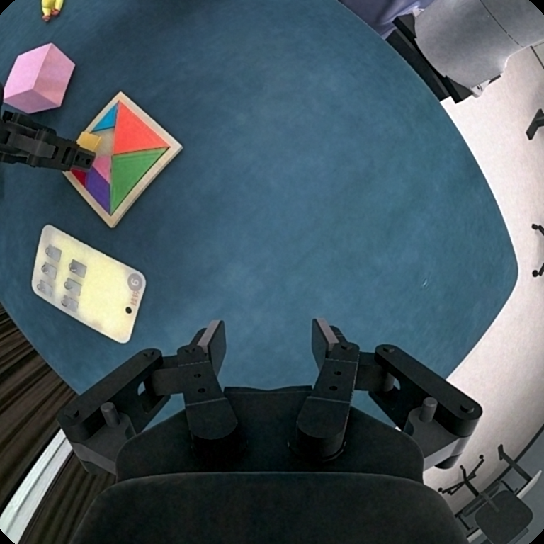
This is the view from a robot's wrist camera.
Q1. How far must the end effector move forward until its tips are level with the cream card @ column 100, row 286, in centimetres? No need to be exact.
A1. 12 cm from the fingertips.

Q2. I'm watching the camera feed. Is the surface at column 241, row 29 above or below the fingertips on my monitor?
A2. The surface at column 241, row 29 appears above the fingertips in the picture.

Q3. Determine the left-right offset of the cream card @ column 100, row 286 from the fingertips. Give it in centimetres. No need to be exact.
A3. Roughly 20 cm left.

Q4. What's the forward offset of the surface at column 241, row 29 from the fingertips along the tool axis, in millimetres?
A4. 138 mm more.

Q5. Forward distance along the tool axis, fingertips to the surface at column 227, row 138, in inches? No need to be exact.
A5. 5 in in the pointing direction.

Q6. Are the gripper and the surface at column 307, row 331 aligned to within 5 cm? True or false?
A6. False.

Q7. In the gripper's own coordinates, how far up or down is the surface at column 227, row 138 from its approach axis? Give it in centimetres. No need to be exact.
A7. In the gripper's frame, the vertical correction needed to align with the surface at column 227, row 138 is 16 cm up.

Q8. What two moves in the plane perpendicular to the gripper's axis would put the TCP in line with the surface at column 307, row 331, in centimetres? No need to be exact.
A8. The sideways and vertical offset from the gripper's axis to the surface at column 307, row 331 is 5 cm right and 6 cm down.

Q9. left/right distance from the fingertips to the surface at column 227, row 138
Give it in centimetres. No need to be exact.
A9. 5 cm left to line up with the surface at column 227, row 138.

